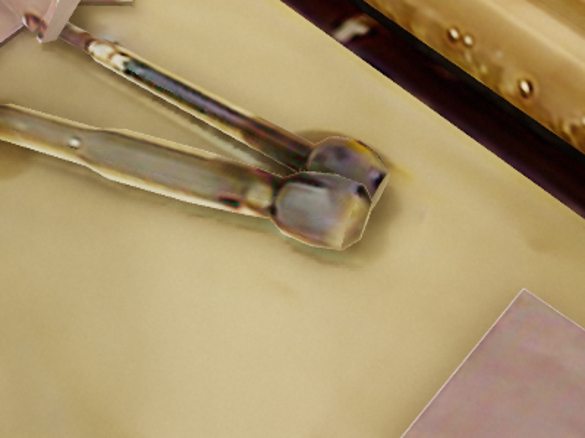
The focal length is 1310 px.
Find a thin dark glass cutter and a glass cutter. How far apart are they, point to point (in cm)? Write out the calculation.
Thin dark glass cutter: pixel (144, 73), depth ≈ 48.9 cm
Glass cutter: pixel (223, 179), depth ≈ 45.1 cm
Difference in the image plane ≈ 5.0 cm
Depth difference = 48.9 - 45.1 = 3.8 cm
Distance = sqrt(difference in the image plane^2 + depth difference^2) = sqrt(5.0^2 + 3.8^2) = 6.3 cm
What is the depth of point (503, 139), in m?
0.50
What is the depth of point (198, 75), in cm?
50.7
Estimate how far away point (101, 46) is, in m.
0.50
